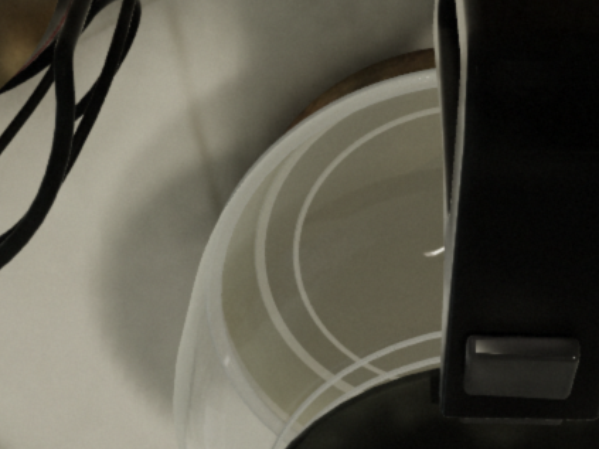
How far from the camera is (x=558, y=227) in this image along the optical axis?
0.25 metres

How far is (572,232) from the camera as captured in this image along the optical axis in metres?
0.25

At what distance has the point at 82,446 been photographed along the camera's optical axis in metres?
0.43

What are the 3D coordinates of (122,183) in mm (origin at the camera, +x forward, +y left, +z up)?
(384, 42, 10)

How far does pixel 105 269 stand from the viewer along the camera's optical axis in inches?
15.70

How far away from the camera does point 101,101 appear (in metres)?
0.29

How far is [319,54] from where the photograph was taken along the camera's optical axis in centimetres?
36.3

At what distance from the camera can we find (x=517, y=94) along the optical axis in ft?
0.80

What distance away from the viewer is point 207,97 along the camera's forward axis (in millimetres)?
370

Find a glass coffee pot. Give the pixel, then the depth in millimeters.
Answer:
(594, 364), 266 millimeters

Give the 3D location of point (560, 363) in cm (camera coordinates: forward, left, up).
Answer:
(26.0, -4.2, -2.2)
